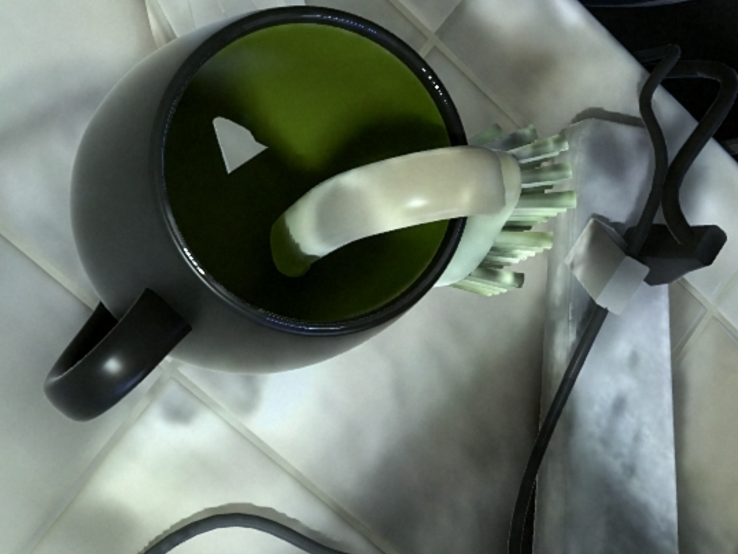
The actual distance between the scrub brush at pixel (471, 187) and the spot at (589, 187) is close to 5.7 in.
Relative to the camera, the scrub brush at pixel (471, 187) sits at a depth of 12.1 in.
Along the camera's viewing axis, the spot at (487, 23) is 17.8 in out.
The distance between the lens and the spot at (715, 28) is 44.8 in.
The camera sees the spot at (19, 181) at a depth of 15.1 in.
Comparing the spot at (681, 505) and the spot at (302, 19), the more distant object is the spot at (681, 505).
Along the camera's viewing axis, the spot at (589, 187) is 17.4 in out.
